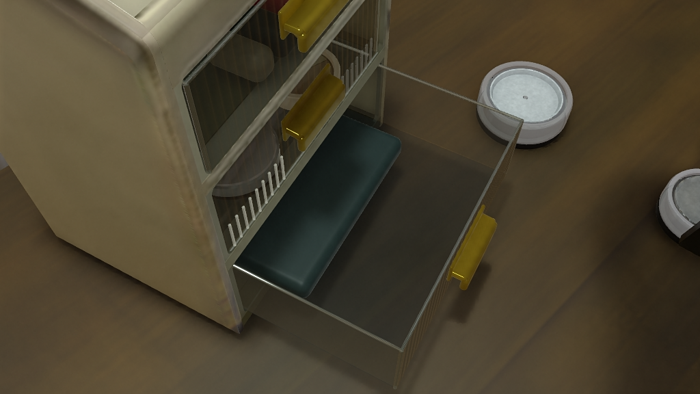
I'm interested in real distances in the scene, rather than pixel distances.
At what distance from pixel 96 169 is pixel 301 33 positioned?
4.93 inches

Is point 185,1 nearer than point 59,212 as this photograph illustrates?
Yes

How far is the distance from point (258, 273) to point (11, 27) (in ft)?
0.686

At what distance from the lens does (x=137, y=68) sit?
24.5 centimetres

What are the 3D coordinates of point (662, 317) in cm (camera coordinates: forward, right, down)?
(44.9, 20.6, 7.9)

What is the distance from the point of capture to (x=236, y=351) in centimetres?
43.3

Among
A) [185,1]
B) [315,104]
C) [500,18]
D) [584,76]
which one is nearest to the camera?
[185,1]

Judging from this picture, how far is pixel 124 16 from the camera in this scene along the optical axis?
23.2 centimetres

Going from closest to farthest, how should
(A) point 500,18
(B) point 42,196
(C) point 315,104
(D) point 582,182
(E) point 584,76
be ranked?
(C) point 315,104 → (B) point 42,196 → (D) point 582,182 → (E) point 584,76 → (A) point 500,18

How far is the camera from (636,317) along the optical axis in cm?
44.9

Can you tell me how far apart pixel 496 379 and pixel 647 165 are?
217 mm

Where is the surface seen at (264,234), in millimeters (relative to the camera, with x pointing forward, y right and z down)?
(436, -55, 24)

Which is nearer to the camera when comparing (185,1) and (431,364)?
(185,1)

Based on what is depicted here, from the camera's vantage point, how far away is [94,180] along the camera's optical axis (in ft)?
1.155

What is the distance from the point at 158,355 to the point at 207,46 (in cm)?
24.0

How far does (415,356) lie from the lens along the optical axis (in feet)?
1.418

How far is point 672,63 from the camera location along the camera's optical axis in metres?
0.584

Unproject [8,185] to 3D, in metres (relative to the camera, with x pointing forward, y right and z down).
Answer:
(0.506, -0.255, -0.008)

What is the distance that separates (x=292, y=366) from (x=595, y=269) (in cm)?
21.7

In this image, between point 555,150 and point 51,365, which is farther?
point 555,150

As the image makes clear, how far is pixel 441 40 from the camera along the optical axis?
1.962 feet

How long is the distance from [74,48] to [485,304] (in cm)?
30.4

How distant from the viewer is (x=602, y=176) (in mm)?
515
